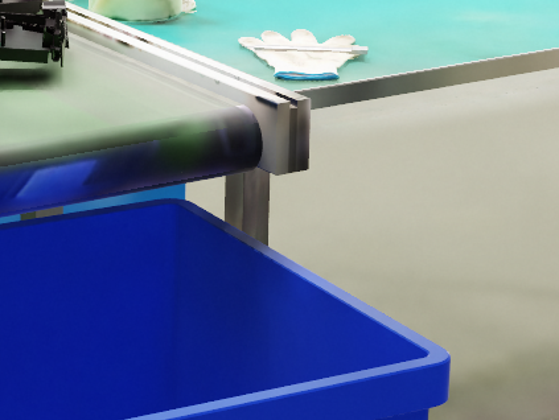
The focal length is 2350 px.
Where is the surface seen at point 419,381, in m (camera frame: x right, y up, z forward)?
(0.133, -0.162, 2.235)

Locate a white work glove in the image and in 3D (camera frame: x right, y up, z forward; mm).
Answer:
[298,61], at (22, 179, 2822)

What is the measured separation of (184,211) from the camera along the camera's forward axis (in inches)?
105.03

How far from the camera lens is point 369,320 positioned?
7.728ft

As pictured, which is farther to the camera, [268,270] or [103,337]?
[103,337]

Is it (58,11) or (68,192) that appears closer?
(68,192)

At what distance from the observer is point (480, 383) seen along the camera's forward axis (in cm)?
398.1

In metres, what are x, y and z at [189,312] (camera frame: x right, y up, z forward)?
(-0.103, -0.117, 2.690)

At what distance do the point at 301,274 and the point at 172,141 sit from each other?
7.87 inches

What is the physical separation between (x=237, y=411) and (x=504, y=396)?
1.847m

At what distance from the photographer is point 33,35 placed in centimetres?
267.9

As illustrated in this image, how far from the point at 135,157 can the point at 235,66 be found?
0.375 metres

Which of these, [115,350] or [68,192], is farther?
[115,350]

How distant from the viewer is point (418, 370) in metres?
2.231

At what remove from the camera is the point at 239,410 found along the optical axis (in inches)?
84.05

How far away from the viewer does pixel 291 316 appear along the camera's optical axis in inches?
98.02

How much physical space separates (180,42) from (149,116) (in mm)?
404

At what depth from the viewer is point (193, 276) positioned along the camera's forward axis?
8.759 ft
